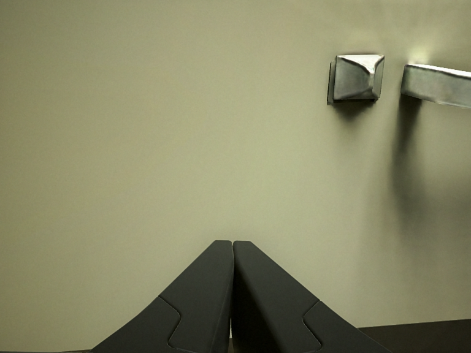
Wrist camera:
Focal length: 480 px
From where the fingers are now, what move reaches point (366, 300)? Give all three directions.

right 5.0 centimetres, then down 4.4 centimetres, then forward 4.6 centimetres

How much lateral travel brings the tool tip in line with point (306, 189)?

right 2.5 centimetres

How far do I need to slide sideways to line up with point (446, 229)?

right 7.8 centimetres

Let me know the depth of point (306, 189).

~15.3 centimetres

Quick check: fingertips to point (446, 229), along the approach axis, how far?

~5.2 centimetres

